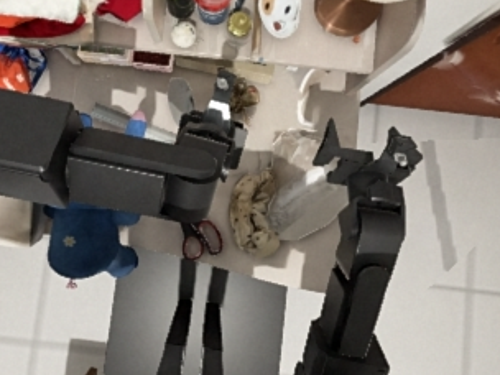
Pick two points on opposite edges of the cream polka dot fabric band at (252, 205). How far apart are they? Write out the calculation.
Actual span ≈ 17.2 cm
Edge pixels: (250, 174), (257, 257)
Apparent span = √((257 - 250)² + (257 - 174)²) = 83 px
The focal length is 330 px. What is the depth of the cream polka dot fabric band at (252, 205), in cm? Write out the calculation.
Distance from the camera = focal length × actual span / apparent span = 330 × 17.2 / 83 = 68.4 cm
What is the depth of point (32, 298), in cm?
142.1
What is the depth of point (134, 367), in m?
1.154
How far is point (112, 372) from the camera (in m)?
1.154
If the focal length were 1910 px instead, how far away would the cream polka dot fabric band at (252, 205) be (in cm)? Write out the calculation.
Distance from the camera = focal length × actual span / apparent span = 1910 × 17.2 / 83 = 395.8 cm
